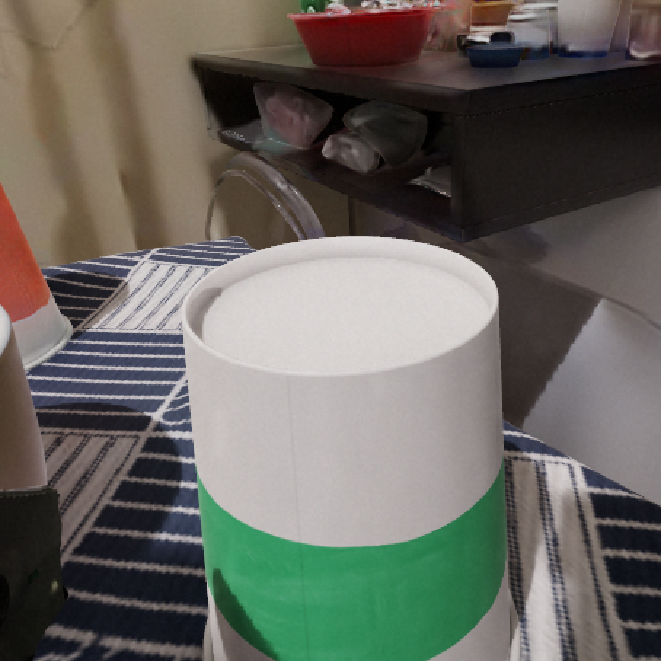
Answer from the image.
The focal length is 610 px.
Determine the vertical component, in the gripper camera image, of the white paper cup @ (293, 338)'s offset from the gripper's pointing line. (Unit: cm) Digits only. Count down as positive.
-2.4
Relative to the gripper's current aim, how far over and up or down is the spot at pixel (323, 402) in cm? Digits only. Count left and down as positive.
[1.0, -1.7]
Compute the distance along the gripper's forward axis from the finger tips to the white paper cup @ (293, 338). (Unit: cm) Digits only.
2.3
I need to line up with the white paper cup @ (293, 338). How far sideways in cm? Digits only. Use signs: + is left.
1.6
